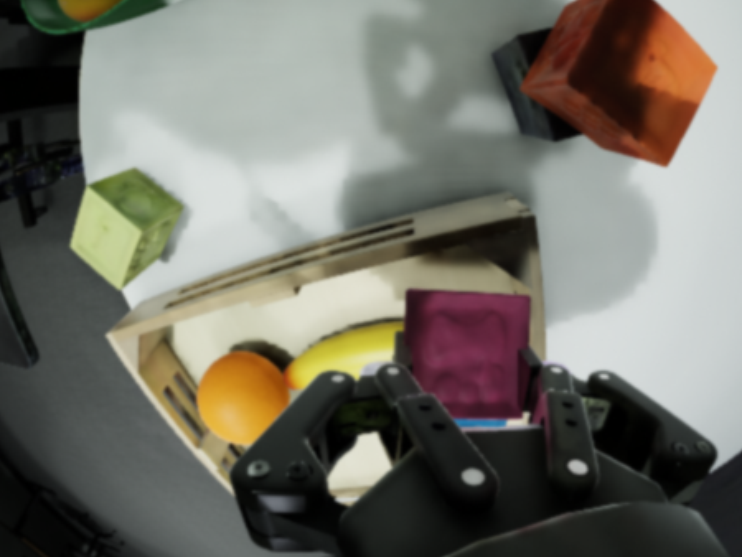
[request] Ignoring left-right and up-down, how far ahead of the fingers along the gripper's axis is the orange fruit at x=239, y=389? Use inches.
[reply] The orange fruit at x=239, y=389: 1.5 inches.
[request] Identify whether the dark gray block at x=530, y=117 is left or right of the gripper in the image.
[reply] right
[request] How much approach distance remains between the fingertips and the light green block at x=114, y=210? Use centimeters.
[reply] Estimated 2.0 centimeters.
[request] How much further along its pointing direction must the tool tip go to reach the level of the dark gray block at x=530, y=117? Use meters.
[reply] 0.043 meters from the fingertips.
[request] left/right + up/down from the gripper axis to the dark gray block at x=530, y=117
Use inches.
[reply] To center the dark gray block at x=530, y=117 on the tool axis, the gripper moves 1.7 inches right and 4.6 inches up.
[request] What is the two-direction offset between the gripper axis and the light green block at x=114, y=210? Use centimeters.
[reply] Move the gripper 19.7 centimeters left and 7.5 centimeters up.
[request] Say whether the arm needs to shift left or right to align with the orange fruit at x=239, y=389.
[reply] It's left for the orange fruit at x=239, y=389.
